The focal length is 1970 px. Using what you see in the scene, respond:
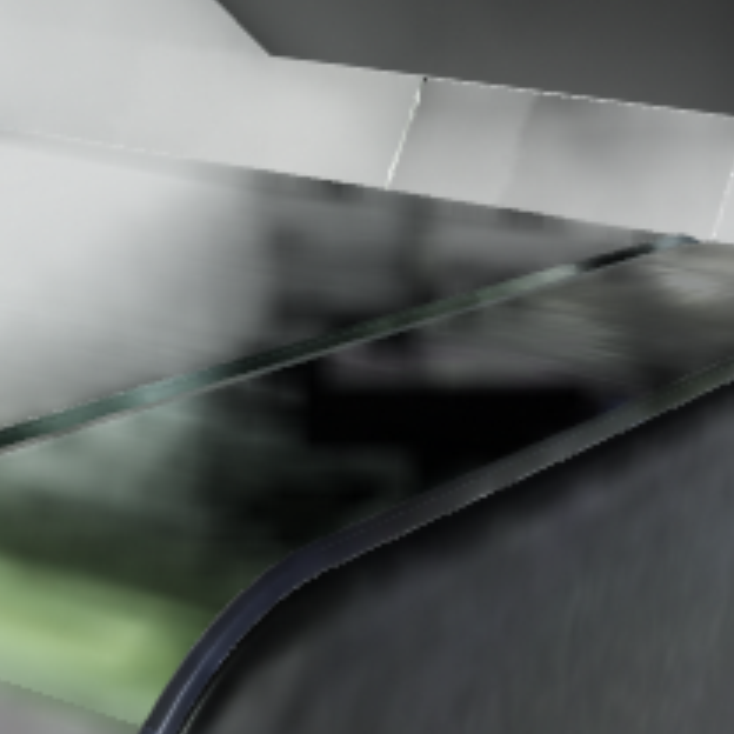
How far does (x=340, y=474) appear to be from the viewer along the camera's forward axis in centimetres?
20.2

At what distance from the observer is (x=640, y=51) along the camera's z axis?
43.4 centimetres

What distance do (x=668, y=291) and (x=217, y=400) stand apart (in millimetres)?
99

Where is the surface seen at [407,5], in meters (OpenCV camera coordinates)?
(0.010, -0.083, 0.456)

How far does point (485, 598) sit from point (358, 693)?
24 millimetres

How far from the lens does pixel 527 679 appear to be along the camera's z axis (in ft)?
0.719

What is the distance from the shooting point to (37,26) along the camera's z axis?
0.445 m

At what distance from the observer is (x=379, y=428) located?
0.219 metres

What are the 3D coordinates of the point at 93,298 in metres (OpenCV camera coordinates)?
(-0.038, -0.009, 0.276)

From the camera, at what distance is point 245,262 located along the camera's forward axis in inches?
12.04

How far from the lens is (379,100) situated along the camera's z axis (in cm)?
56.6

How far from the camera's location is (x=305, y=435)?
0.705ft

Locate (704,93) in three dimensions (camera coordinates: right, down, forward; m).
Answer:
(0.076, -0.062, 0.443)

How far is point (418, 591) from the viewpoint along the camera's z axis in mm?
195

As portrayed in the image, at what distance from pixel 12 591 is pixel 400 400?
0.065 meters
